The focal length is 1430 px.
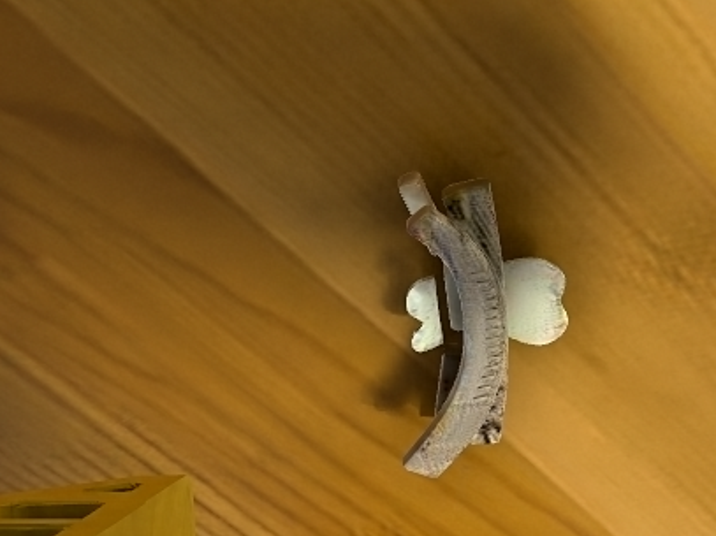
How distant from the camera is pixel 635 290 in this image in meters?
0.221

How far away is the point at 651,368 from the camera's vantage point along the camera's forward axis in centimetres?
23.2

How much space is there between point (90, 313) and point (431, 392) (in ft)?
0.185

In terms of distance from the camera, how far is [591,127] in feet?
0.656

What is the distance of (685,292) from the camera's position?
0.723 ft

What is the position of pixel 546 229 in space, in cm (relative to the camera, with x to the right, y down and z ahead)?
(2.8, -0.6, 21.3)

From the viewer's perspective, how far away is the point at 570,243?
21.5 centimetres

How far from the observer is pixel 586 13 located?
18.7 cm

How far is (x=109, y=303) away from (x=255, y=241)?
1.07 inches

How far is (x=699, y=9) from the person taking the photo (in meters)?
0.186

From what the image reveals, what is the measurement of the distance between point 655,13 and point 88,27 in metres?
0.075

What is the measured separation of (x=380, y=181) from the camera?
208mm

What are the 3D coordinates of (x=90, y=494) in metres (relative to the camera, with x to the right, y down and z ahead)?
(-0.029, 0.025, 0.160)

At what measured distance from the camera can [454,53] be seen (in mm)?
193

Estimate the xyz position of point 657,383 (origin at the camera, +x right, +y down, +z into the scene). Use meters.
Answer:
(0.049, 0.019, 0.234)
